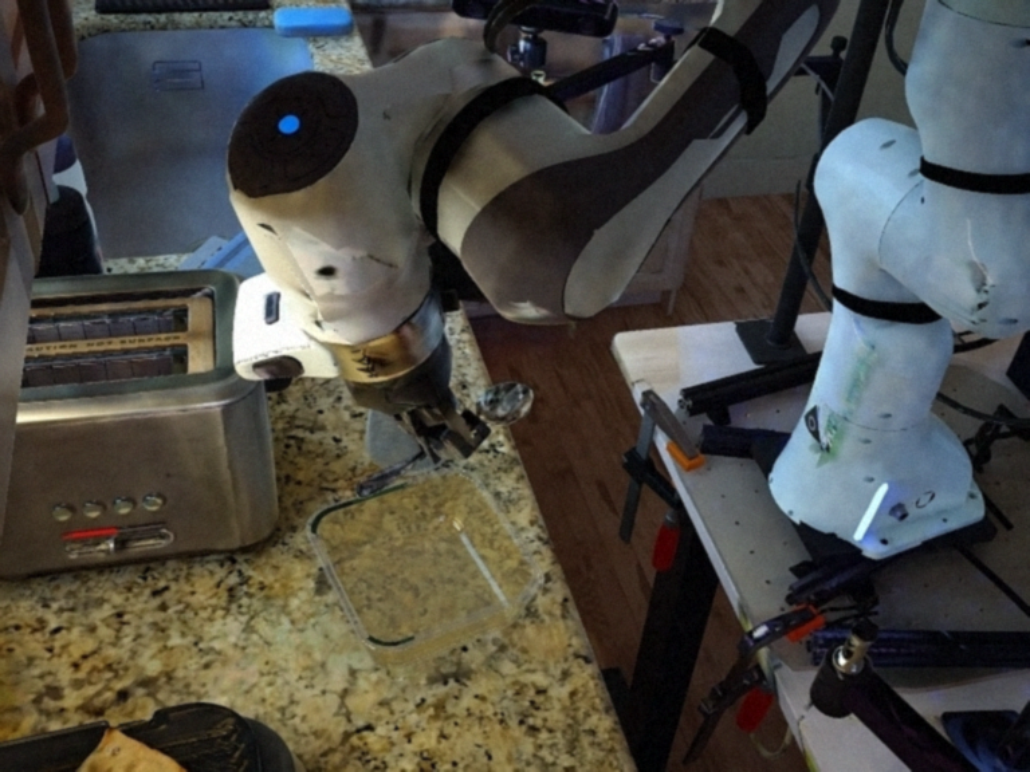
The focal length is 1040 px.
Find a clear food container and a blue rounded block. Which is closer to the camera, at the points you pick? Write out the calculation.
Clear food container: pixel (427, 595), depth ≈ 90.7 cm
Blue rounded block: pixel (326, 22), depth ≈ 179.4 cm
Compare the depths: 90.7 < 179.4
Answer: clear food container
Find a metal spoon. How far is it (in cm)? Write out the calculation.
Location: (500, 398)
Edges: (474, 404), (532, 404)
Size in the image = 532 - 474 = 58 px
Physical size ≈ 4.9 cm
Distance from the camera = focal length · physical size / size in the image = 1040 · 4.9 / 58 = 87.9 cm
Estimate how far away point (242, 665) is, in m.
0.85
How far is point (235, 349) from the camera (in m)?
0.63
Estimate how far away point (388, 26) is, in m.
2.06
